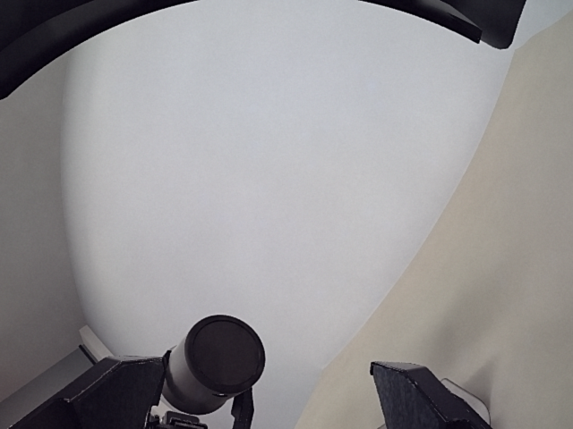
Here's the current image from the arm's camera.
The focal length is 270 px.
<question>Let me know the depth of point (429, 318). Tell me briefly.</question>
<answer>The camera sees point (429, 318) at a depth of 14.5 inches.</answer>
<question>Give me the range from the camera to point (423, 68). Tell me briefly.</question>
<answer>In this image, the depth of point (423, 68) is roughly 20.1 inches.</answer>
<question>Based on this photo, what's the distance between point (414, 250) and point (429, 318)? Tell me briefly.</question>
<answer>A string stretched from point (414, 250) to point (429, 318) would measure 12.3 inches.</answer>
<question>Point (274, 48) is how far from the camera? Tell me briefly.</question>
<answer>Along the camera's viewing axis, point (274, 48) is 25.2 inches out.</answer>
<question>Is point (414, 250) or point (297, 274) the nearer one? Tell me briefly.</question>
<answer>Looking at point (414, 250) and point (297, 274), what sits nearer the lens is point (414, 250).</answer>
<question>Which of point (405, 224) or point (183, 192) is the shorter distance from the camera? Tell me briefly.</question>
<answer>Between point (405, 224) and point (183, 192), the one more in the foreground is point (405, 224).</answer>
